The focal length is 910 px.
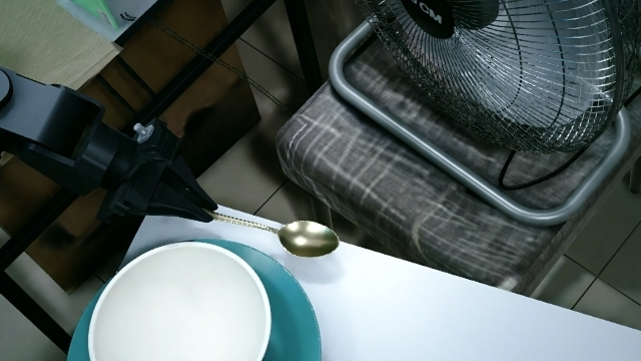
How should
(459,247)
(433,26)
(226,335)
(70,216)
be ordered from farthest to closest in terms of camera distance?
(70,216) > (459,247) > (433,26) > (226,335)

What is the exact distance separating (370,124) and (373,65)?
0.108 meters

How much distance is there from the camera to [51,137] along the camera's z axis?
0.834 metres

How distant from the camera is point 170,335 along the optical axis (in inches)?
35.03

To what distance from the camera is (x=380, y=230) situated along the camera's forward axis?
52.15 inches

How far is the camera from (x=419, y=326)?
881 millimetres

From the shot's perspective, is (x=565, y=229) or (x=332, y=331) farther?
(x=565, y=229)

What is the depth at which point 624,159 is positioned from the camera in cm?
130.1

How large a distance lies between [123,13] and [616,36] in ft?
1.917

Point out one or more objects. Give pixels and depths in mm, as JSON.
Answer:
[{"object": "electric fan", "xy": [539, 38], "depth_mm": 1033}]

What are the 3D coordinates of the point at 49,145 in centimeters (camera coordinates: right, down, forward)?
(-24.7, -3.2, 83.1)

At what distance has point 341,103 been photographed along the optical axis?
1382mm

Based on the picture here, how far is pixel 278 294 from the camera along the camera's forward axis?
889 mm

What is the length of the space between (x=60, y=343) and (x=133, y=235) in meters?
0.408

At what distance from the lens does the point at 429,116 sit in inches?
53.18

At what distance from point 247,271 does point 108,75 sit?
2.420ft

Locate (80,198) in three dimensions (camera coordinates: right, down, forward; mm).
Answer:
(-427, 31, 1621)

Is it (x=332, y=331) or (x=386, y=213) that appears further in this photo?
(x=386, y=213)
